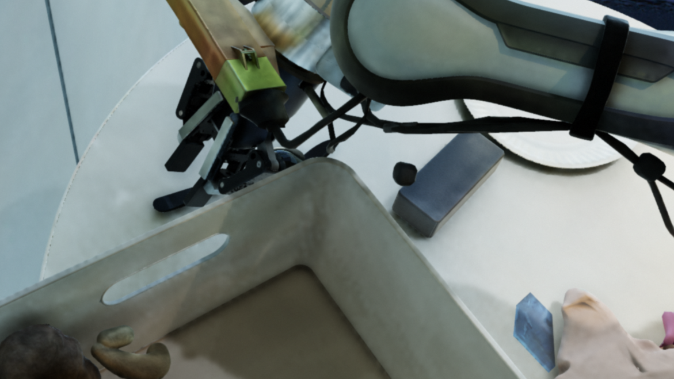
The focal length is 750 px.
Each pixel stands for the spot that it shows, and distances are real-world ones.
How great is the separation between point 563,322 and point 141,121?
459mm

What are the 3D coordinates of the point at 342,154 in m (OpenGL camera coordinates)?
(0.005, 0.036, -0.778)

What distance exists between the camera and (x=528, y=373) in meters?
0.67

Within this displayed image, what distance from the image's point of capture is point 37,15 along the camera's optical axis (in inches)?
42.54

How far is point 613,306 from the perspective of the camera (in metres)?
0.73

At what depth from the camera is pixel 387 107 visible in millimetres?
825

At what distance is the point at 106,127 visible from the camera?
747 mm

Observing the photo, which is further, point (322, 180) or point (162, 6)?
point (162, 6)

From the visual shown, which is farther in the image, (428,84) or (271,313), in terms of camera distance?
(271,313)

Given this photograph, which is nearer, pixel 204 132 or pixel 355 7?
pixel 355 7

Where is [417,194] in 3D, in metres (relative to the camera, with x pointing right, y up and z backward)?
(0.078, -0.005, -0.726)

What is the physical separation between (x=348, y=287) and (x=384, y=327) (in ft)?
0.16

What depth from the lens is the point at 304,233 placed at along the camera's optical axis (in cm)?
64.6

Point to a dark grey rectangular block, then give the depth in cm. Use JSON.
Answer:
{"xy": [426, 215], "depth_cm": 71.5}

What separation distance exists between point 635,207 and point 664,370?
235 millimetres

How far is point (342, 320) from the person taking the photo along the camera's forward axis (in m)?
0.67

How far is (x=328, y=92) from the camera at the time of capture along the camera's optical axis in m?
0.82

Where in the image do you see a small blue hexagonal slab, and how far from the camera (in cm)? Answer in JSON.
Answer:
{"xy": [529, 323], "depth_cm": 70.1}

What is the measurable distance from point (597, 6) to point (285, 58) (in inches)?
22.39
